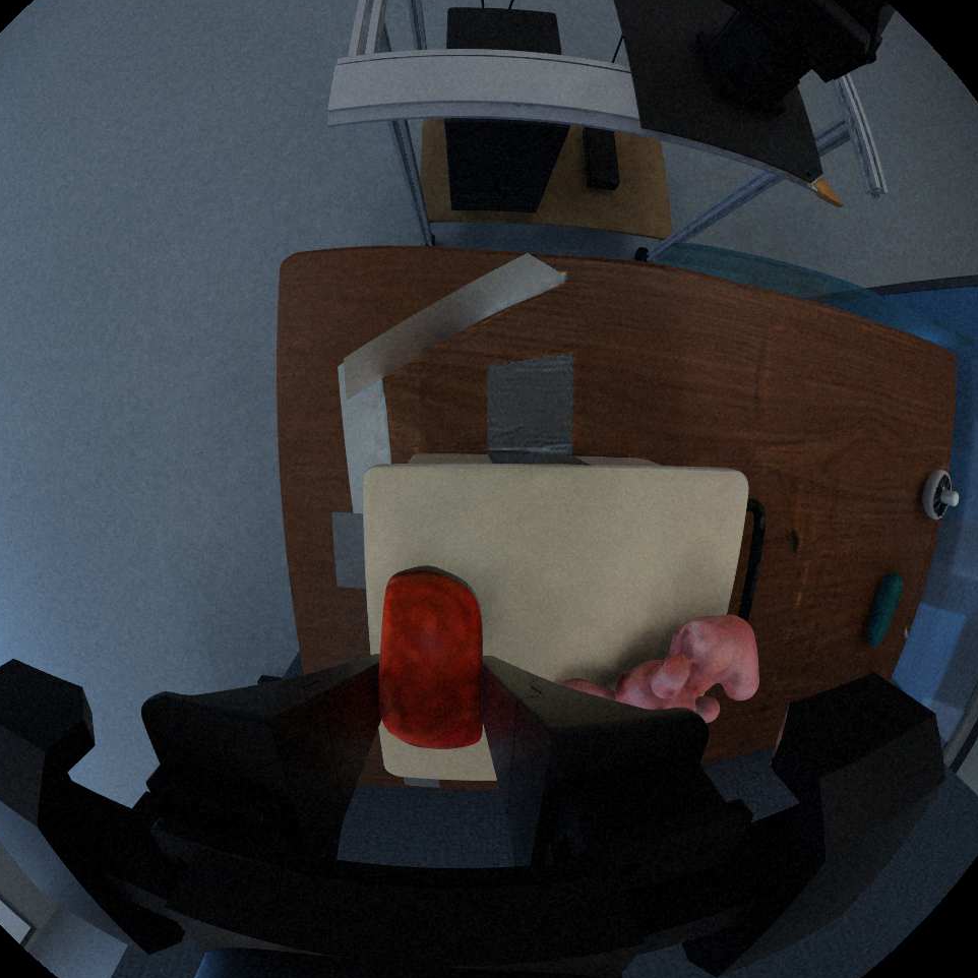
In the approach direction, what's the distance between the fingertips and the drawer at (745, 600) (cm)? Answer: 9.3 cm from the fingertips.
For a straight-on approach to the teal toy cucumber at (882, 614), what lateral and vertical repositioning does the gripper need first (cm)? Answer: Roughly 38.7 cm to the right and 7.8 cm down.
gripper has to go right for the drawer at (745, 600)? True or false? Answer: true
depth of the teal toy cucumber at (882, 614)
(Unit: cm) Answer: 25.3 cm from the camera.
